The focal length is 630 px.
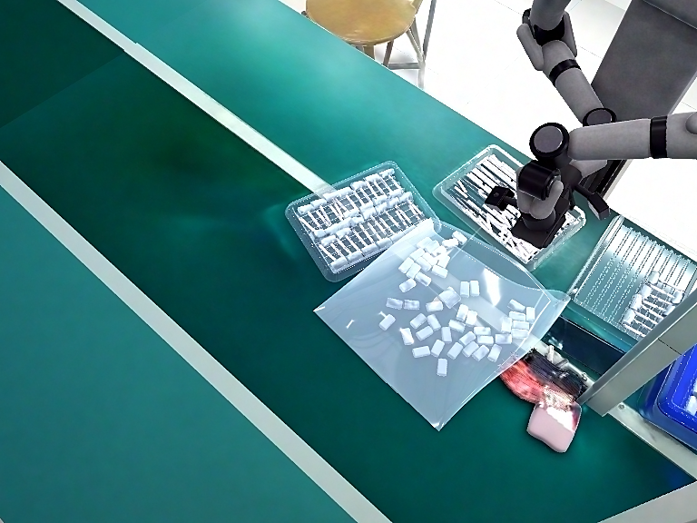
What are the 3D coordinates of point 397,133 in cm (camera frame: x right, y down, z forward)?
(12.3, -32.0, 155.7)

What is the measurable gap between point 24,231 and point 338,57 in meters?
0.894

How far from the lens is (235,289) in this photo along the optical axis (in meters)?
1.318

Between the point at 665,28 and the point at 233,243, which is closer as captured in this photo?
the point at 665,28

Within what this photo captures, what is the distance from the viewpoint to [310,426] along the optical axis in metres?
1.175

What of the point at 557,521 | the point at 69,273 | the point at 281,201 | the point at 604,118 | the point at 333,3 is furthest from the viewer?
the point at 333,3

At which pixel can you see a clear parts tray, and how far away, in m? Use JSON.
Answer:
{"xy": [441, 191], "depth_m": 1.437}

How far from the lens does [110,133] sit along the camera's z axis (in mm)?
1527

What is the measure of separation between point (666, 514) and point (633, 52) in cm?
105.1

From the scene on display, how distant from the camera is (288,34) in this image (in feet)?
5.670

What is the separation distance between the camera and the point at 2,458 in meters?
1.116

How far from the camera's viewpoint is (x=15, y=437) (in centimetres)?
113.6

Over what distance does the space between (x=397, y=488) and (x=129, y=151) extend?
98.4 cm

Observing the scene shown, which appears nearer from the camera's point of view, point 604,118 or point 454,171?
point 604,118

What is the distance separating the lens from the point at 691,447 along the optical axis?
1177 mm

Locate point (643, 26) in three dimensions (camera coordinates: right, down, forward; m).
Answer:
(0.552, -0.440, 1.172)

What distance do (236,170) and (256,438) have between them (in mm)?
642

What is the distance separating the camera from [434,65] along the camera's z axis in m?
2.771
